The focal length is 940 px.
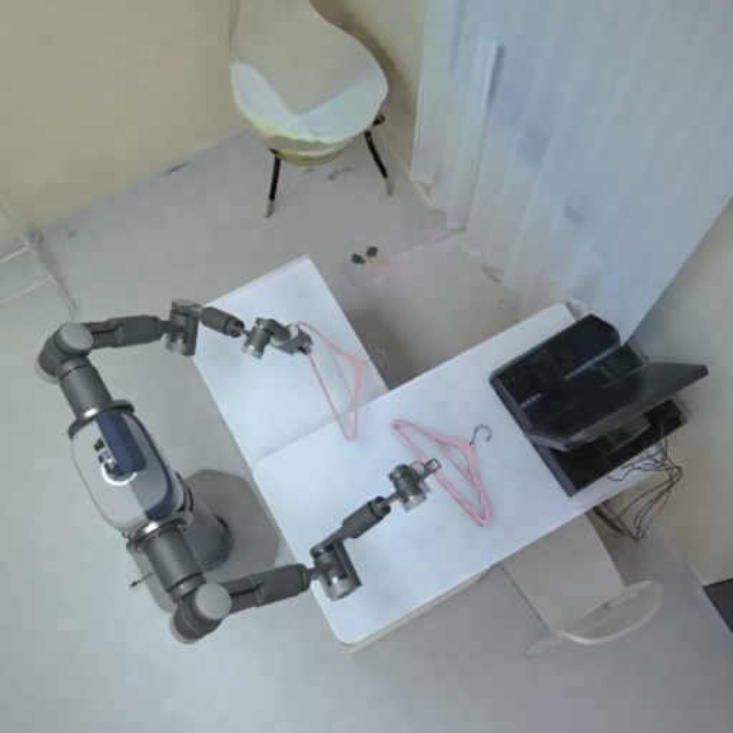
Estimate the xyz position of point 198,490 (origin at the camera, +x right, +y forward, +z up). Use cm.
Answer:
(-62.7, 350.5, -46.2)

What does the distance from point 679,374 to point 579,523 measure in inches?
30.98

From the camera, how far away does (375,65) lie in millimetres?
3327

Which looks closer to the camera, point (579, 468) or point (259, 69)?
point (579, 468)

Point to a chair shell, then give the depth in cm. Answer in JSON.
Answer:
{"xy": [275, 93], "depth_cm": 331.2}

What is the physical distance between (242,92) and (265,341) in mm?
1213

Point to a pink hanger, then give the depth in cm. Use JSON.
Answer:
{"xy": [355, 361], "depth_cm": 282.5}

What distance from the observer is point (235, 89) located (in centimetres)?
329.8

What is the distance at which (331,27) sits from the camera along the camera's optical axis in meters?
3.377

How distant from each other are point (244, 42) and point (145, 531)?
1895 mm

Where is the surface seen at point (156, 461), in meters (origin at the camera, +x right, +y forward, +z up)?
(-0.505, 2.263, -0.229)

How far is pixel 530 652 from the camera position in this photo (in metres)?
3.247

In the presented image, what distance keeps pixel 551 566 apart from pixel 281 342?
1.160m

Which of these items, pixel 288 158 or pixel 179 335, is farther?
pixel 288 158

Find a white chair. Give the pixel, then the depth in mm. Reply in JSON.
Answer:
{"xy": [573, 581], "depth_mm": 3017}

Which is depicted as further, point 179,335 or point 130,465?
point 179,335

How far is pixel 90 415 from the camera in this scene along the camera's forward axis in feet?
7.605

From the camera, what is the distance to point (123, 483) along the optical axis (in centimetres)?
225.2

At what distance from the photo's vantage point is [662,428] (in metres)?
2.725

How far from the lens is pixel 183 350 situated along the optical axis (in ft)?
8.908
